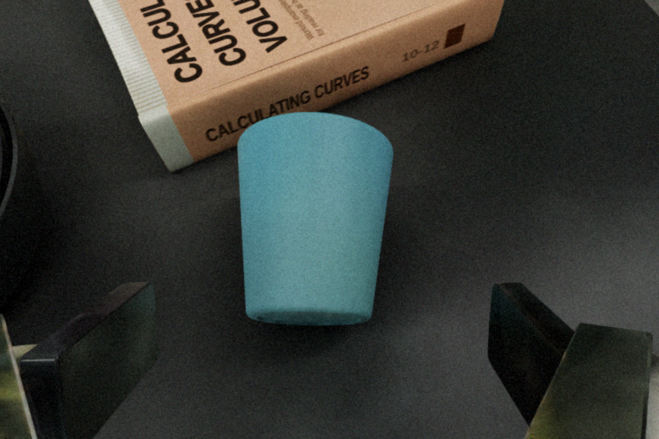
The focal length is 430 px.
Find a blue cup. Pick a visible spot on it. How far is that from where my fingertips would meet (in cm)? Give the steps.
Where the fingertips would meet: at (325, 299), depth ≈ 12.4 cm
Blue cup: at (300, 258), depth ≈ 17.0 cm
Forward = object depth − fingertip depth = 17.0 − 12.4 = 4.6 cm
Right of the fingertips ≈ -1.2 cm
Down from the fingertips ≈ -0.7 cm
Total distance = √(forward² + right² + down²) = √(4.6² + (-1.2)² + (-0.7)²) = 4.8 cm
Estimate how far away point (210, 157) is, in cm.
26.5
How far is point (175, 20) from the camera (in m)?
0.264
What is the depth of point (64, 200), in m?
0.250
